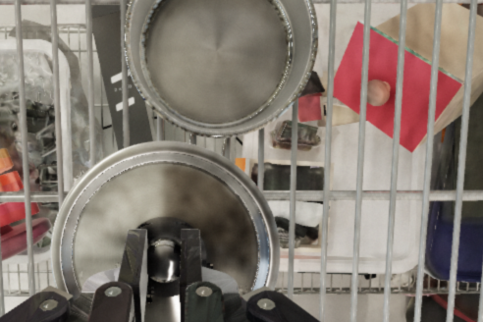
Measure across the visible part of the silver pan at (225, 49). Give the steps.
True span ≈ 9.7 cm
Opposite edges: (125, 61), (315, 61)
Span in the image = 315 - 125 = 190 px
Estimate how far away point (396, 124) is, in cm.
25.0
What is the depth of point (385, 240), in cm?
68.3
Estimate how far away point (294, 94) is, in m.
0.218
